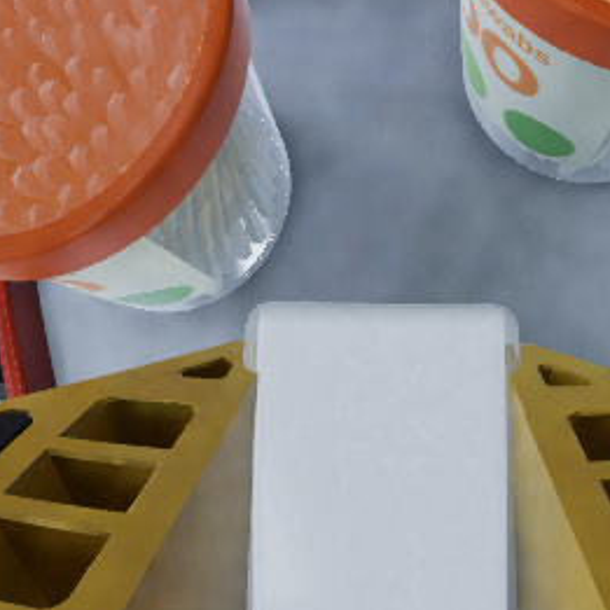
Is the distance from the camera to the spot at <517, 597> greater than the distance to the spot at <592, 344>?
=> No
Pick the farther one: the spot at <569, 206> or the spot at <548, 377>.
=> The spot at <569, 206>
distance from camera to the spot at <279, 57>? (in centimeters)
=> Around 17.8 cm
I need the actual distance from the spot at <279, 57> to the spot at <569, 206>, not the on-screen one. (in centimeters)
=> Around 7.9 cm
